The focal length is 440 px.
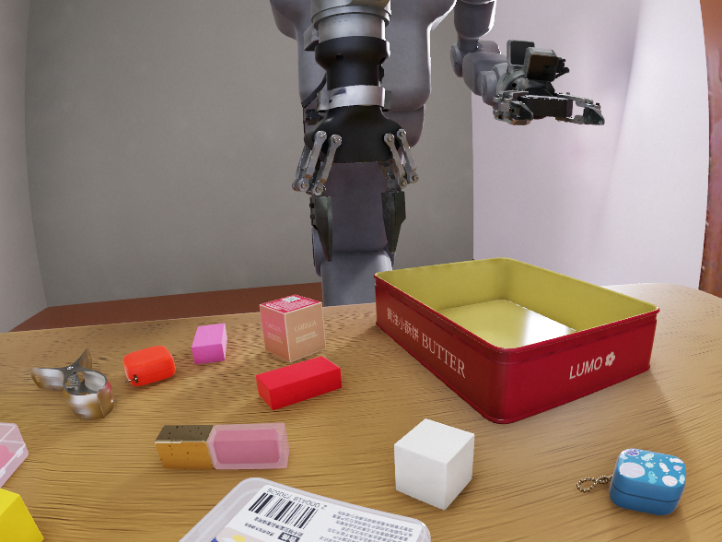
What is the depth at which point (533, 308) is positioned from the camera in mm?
481

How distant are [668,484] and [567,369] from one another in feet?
0.406

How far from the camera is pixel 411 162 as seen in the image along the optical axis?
407 mm

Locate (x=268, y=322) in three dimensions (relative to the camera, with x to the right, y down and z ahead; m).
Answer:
(-0.086, 0.047, 0.405)

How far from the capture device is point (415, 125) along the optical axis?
700mm

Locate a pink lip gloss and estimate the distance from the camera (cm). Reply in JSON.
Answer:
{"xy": [169, 444], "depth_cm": 23.5}

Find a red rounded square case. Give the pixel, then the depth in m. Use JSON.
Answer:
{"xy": [152, 365], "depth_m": 0.354}

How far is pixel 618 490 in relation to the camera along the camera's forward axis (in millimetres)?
177

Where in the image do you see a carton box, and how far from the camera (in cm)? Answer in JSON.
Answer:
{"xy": [304, 317], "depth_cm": 39.6}

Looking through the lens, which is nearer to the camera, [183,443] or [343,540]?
[343,540]

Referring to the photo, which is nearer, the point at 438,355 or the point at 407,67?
the point at 438,355

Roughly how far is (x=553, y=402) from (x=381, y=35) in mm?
336

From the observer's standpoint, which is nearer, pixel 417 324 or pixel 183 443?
pixel 183 443

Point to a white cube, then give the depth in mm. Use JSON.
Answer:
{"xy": [425, 453], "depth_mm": 201}

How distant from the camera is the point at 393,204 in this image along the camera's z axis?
417mm

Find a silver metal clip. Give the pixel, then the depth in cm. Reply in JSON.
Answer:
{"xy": [78, 409], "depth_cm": 29.1}

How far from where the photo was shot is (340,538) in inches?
5.72

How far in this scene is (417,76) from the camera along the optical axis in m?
0.640

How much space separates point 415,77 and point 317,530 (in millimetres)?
638

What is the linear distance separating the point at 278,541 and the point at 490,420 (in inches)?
6.96

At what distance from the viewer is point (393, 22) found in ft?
2.019

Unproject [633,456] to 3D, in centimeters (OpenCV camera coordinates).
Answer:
(14.2, 9.6, 18.7)
